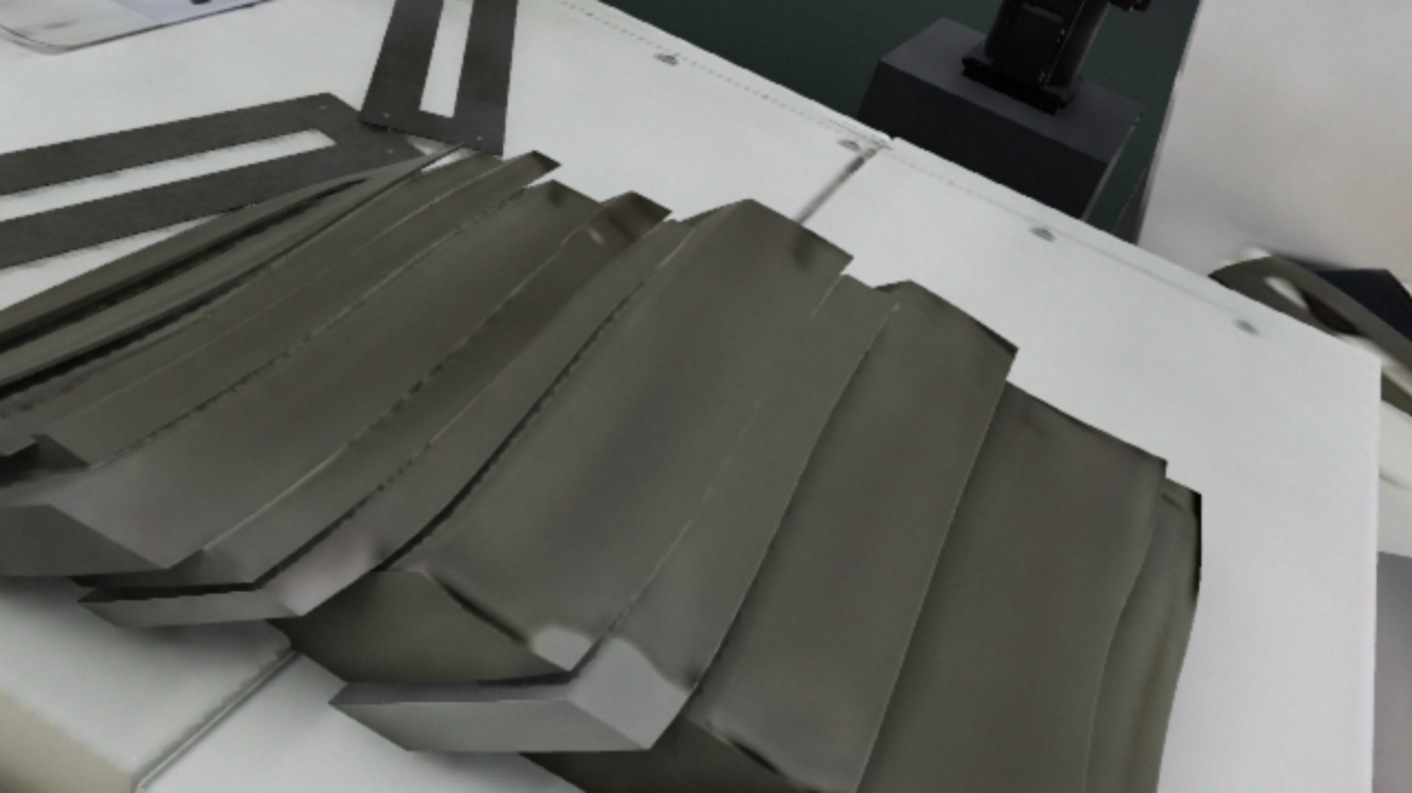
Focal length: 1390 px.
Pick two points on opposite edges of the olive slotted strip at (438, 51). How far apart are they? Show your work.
Actual size ≈ 5.5 cm
Endpoints: (383, 38), (511, 69)
Apparent size = sqrt((511 - 383)^2 + (69 - 38)^2) = 132 px
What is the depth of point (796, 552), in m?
0.34
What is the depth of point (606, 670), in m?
0.28
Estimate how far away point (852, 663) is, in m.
0.31
